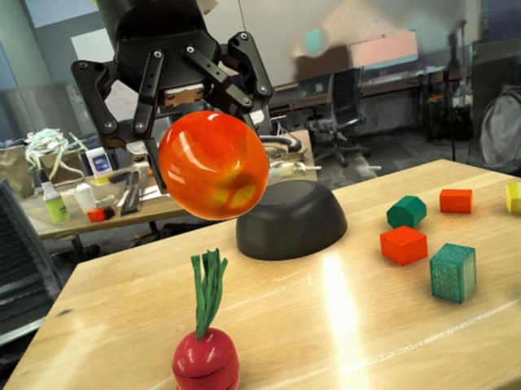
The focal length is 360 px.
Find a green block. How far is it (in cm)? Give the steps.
Location: (417, 210)
Edge pixels: (391, 227), (421, 199)
Span in pixels = √((421 − 391)² + (227 − 199)²) = 41 px
True span ≈ 5.2 cm
Depth = focal length × true span / span in pixels = 360 × 5.2 / 41 = 45.7 cm
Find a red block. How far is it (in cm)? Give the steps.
Location: (395, 247)
Edge pixels: (381, 254), (426, 237)
Span in pixels = √((426 − 381)² + (254 − 237)²) = 48 px
True span ≈ 5.3 cm
Depth = focal length × true span / span in pixels = 360 × 5.3 / 48 = 39.8 cm
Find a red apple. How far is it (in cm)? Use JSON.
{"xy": [203, 179], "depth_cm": 22.2}
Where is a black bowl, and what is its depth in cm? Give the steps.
Location: (316, 221)
Edge pixels: (235, 230), (342, 209)
Span in pixels = √((342 − 235)² + (230 − 209)²) = 109 px
True span ≈ 15.5 cm
Depth = focal length × true span / span in pixels = 360 × 15.5 / 109 = 51.2 cm
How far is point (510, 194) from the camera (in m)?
0.44
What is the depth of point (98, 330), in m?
0.41
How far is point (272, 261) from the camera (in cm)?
47.2
